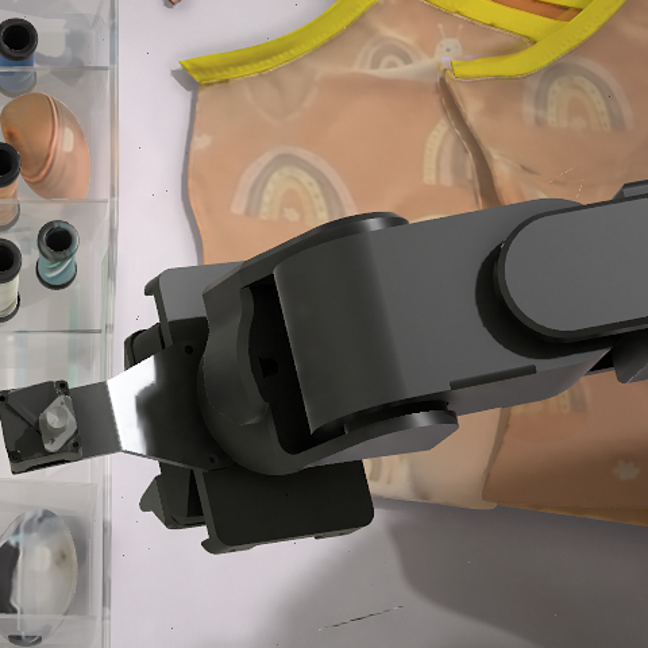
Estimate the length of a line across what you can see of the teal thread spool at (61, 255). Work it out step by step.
Actual span ≈ 1.5 cm
Opposite edges: (39, 254), (75, 256)
Span in pixels = √((75 - 39)² + (256 - 254)²) = 36 px
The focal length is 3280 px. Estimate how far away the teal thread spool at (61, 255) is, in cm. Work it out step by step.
Distance = focal length · actual span / span in pixels = 3280 · 1.5 / 36 = 136.7 cm
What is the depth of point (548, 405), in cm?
137.4
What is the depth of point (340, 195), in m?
1.416
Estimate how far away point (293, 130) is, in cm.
142.7
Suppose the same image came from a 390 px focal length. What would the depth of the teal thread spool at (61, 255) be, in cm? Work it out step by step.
Distance = focal length · actual span / span in pixels = 390 · 1.5 / 36 = 16.2 cm
